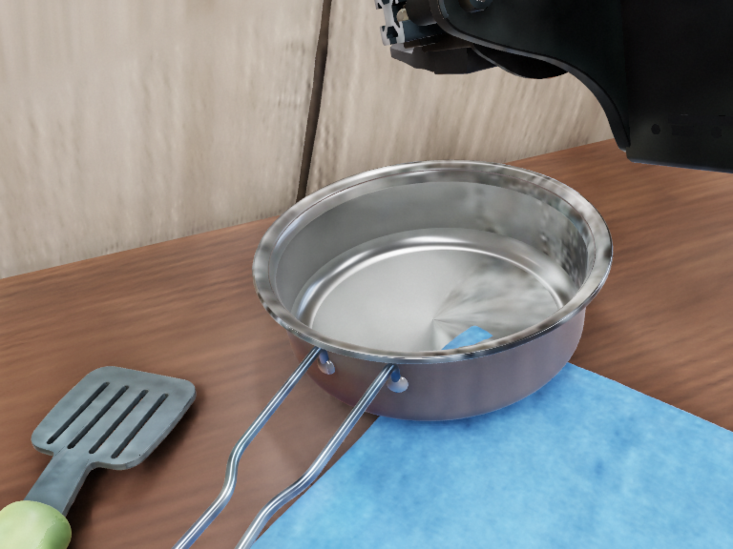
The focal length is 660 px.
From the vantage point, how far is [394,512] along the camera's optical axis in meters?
0.15

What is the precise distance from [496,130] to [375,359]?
0.503ft

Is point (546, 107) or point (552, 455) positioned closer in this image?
point (552, 455)

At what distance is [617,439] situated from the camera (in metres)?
0.16

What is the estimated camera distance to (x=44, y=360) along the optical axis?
0.20 meters

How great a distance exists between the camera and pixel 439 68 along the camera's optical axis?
5.49 inches

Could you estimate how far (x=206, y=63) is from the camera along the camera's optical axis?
8.40 inches

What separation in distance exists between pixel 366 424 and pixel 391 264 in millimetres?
67

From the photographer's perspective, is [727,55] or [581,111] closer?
[727,55]

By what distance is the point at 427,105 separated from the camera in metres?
0.25

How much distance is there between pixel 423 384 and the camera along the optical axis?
0.515 feet

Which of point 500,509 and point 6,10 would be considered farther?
point 6,10

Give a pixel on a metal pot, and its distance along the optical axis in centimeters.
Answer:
[395,260], 23.0 centimeters

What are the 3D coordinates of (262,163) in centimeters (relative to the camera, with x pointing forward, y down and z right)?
(24.2, -4.1, -3.8)

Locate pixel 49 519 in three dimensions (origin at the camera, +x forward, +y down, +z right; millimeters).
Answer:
(146, 55, -71)

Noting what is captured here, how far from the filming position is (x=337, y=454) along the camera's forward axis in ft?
0.56

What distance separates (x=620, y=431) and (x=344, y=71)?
0.15 meters

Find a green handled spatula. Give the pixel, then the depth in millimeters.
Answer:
[27,518], 145 millimeters

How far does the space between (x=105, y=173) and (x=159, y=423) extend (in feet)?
0.32
